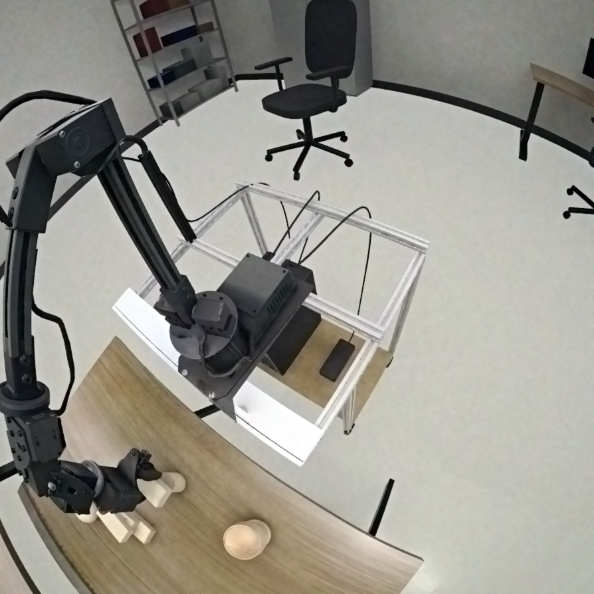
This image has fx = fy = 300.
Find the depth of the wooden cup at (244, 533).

Approximately 27.9 centimeters.

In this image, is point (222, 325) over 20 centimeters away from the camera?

yes

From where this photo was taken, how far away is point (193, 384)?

43.8 centimeters.

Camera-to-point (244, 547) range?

Depth: 26.6 centimeters.

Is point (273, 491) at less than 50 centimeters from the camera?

yes

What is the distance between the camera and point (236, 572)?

Around 26.9 centimeters.

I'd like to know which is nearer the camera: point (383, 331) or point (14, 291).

It looks like point (14, 291) is nearer.

